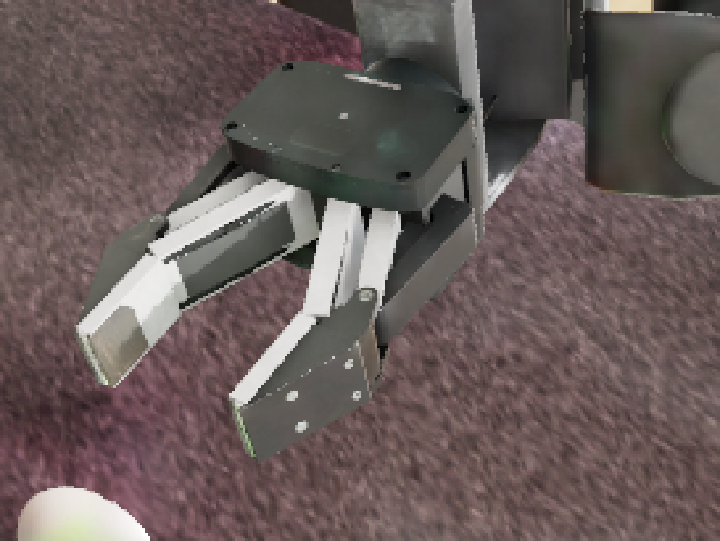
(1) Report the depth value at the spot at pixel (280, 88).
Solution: 42.2 centimeters.
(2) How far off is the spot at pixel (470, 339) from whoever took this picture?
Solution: 57.8 centimeters.
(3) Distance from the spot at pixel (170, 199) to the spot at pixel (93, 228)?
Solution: 4.2 centimeters.
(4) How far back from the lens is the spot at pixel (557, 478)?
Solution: 54.4 centimeters.
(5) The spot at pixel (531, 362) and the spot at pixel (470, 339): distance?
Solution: 2.9 centimeters.
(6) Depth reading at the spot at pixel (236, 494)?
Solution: 51.8 centimeters.
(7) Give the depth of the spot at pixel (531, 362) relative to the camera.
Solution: 57.5 centimeters.
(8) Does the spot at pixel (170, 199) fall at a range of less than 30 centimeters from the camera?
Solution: No.
